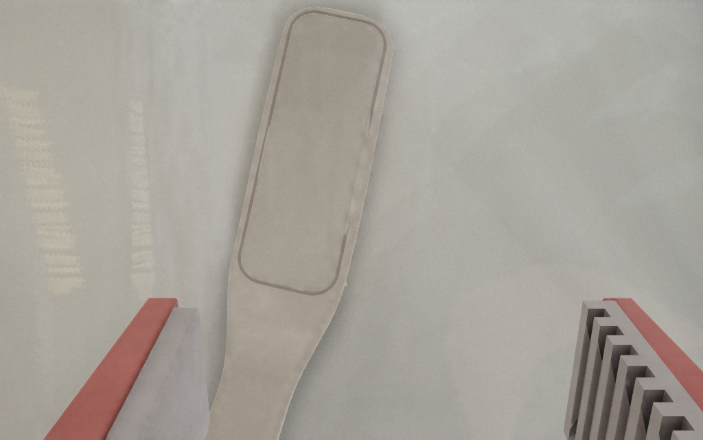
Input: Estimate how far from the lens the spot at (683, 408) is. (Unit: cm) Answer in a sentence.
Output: As far as I can tell, the spot at (683, 408) is 6.0 cm from the camera.
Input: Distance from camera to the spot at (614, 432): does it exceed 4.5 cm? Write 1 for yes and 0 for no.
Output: 1
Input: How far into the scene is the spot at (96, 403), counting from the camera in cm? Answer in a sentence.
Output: Measured from the camera, the spot at (96, 403) is 6.2 cm away.
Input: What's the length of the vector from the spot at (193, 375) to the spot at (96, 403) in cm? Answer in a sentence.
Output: The straight-line distance between the spot at (193, 375) and the spot at (96, 403) is 1.7 cm.
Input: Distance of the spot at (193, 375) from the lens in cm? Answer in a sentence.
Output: Relative to the camera, the spot at (193, 375) sits at a depth of 7.8 cm.
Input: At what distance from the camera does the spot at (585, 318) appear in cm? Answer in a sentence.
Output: The camera is separated from the spot at (585, 318) by 7.9 cm.
